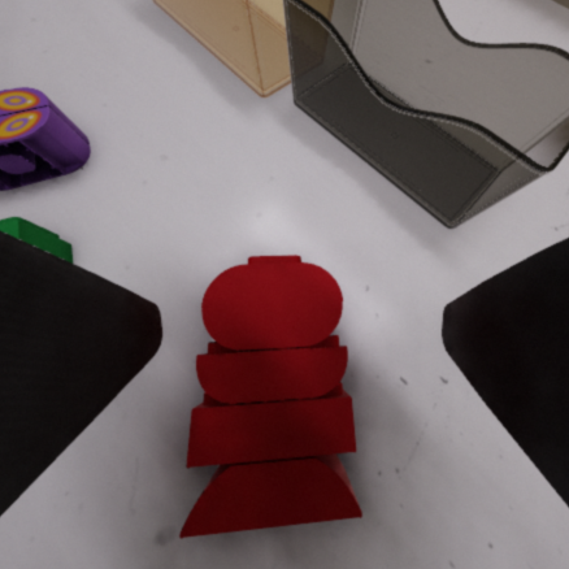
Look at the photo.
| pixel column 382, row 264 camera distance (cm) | 15.5 |
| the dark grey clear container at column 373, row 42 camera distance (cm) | 16.0 |
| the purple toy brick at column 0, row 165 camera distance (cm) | 16.2 |
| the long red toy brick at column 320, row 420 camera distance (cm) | 11.3 |
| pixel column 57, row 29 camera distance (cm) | 20.9 |
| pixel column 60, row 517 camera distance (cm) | 14.5 |
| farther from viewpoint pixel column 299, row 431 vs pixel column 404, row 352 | pixel column 404, row 352 |
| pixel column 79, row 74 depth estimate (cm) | 19.8 |
